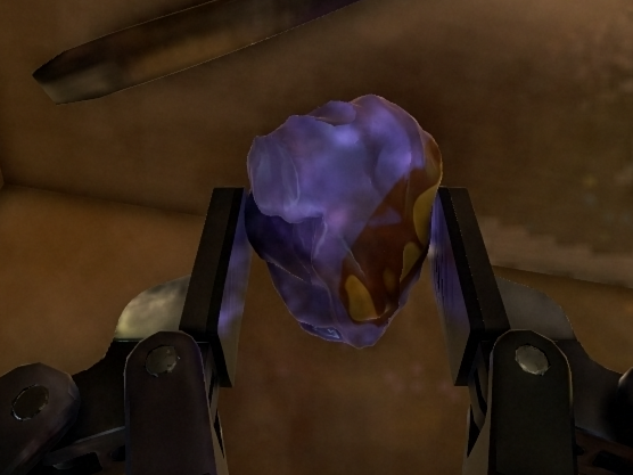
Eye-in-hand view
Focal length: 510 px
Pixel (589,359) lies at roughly 9.1 centimeters from the camera.
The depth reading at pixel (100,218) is 16.6 centimeters.
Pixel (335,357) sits 15.3 centimeters from the camera.
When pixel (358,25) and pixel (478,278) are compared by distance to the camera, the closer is pixel (478,278).
